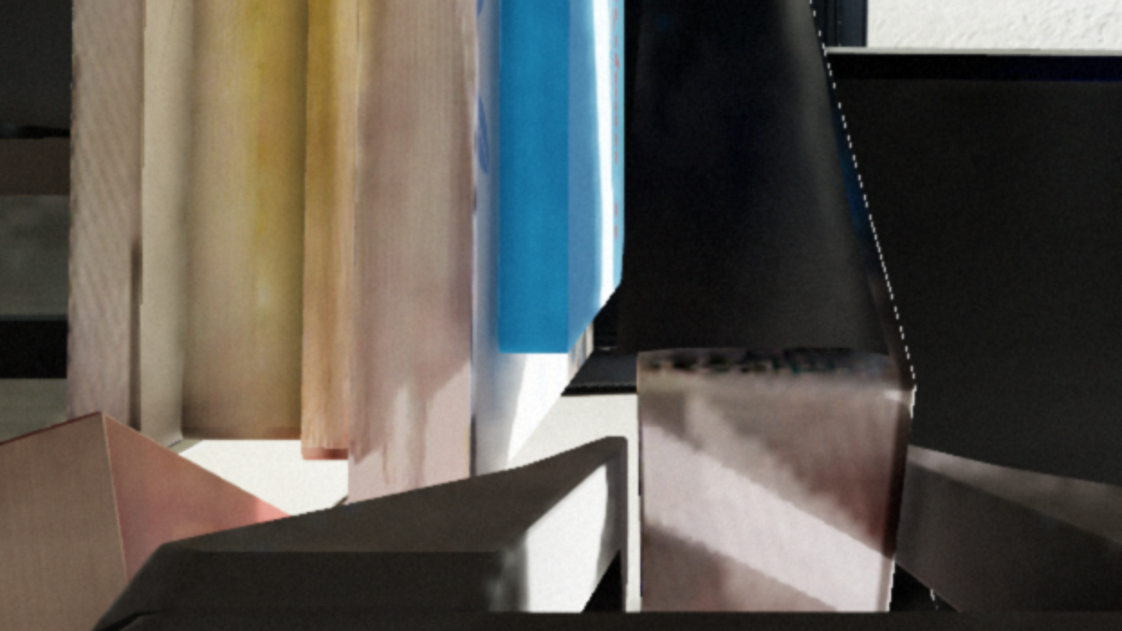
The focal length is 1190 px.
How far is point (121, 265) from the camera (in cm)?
22.2
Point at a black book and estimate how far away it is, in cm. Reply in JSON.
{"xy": [780, 448], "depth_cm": 10.0}
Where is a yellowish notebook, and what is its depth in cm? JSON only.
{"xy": [325, 327], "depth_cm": 23.2}
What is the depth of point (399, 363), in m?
0.231
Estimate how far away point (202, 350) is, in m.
0.239
